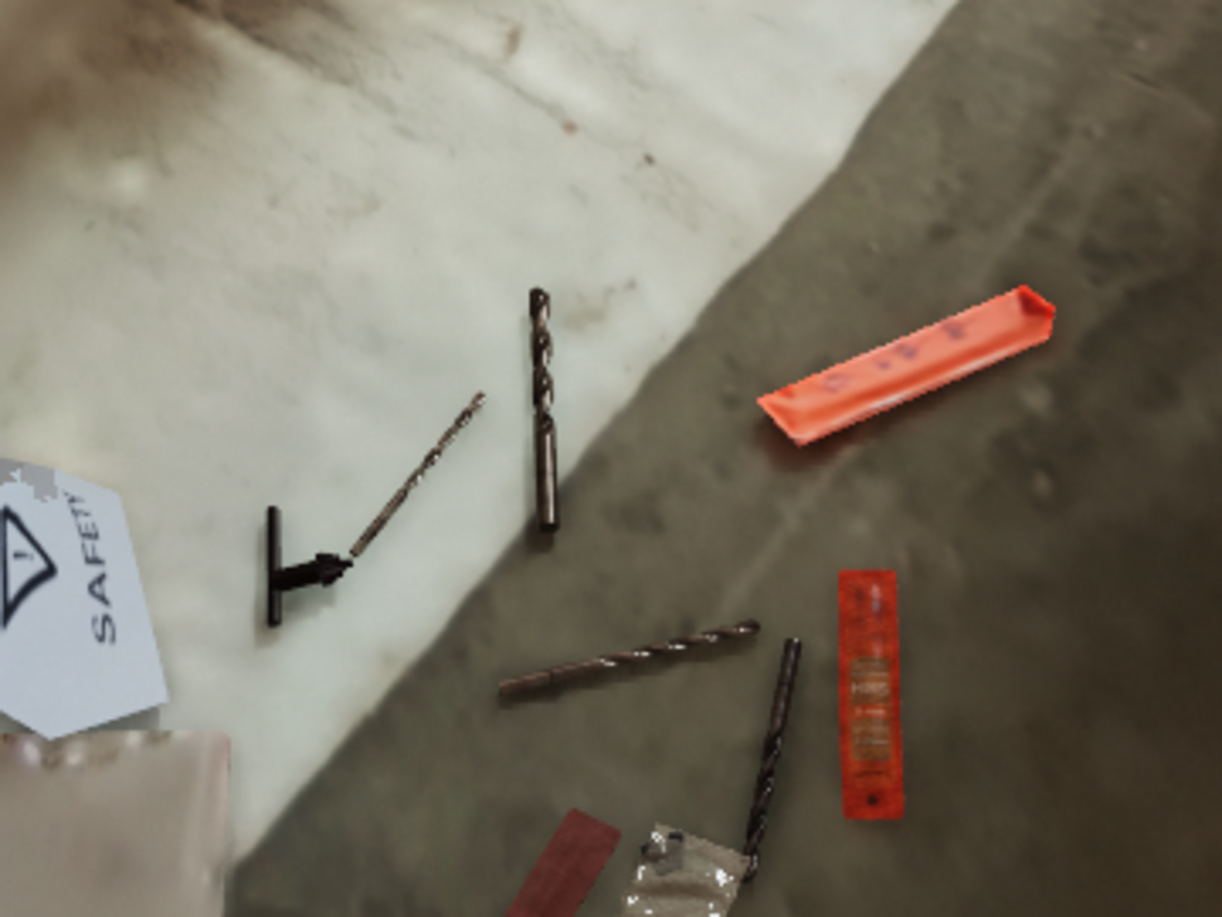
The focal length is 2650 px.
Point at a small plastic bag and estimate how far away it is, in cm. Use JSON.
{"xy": [670, 915], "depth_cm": 97.2}
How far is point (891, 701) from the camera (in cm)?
101.9
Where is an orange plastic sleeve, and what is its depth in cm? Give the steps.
Position in the image: (836, 385)
Opposite edges: (777, 423), (1051, 305)
Size in the image = sqrt((1051 - 777)^2 + (423 - 305)^2) = 298 px
True size: about 12.8 cm
Distance = focal length * true size / size in the image = 2650 * 12.8 / 298 = 113.8 cm
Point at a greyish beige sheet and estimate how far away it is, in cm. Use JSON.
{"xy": [18, 908], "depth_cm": 101.0}
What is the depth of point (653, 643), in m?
1.04
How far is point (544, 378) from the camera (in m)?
1.12
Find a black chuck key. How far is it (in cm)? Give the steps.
Position in the image: (293, 579)
Opposite edges: (265, 567), (346, 567)
Size in the image = 346 - 265 = 81 px
True size: about 3.4 cm
Distance = focal length * true size / size in the image = 2650 * 3.4 / 81 = 111.2 cm
